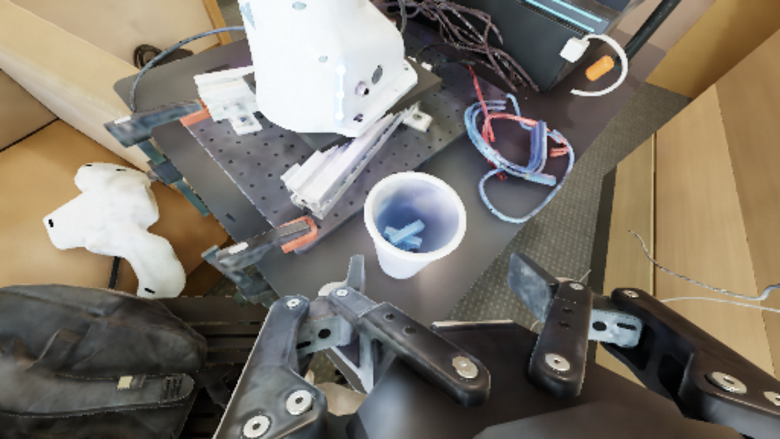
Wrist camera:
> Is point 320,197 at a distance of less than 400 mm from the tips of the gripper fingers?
Yep.
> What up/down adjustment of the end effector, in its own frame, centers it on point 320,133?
Up by 79 mm.
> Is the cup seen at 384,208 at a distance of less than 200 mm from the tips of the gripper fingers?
Yep.
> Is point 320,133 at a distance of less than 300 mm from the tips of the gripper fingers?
Yep.
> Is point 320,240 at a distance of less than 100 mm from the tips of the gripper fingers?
Nope.
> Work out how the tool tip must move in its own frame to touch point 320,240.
Left by 103 mm, down by 42 mm, forward by 145 mm.
